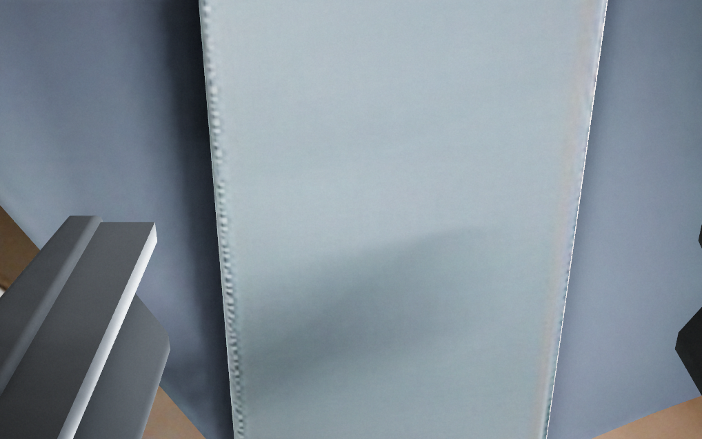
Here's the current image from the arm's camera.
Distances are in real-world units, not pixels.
Can you measure pixel column 592, row 169 to pixel column 110, row 188?
=> 10.3 centimetres
What distance separates pixel column 345, row 345 from pixel column 374, row 367?
=> 0.9 centimetres
does pixel column 374, row 367 exceed 30 centimetres in distance from the camera
=> No
Compare pixel column 245, row 160 with pixel column 87, row 236: which one is closer to the camera?
=> Pixel column 87, row 236
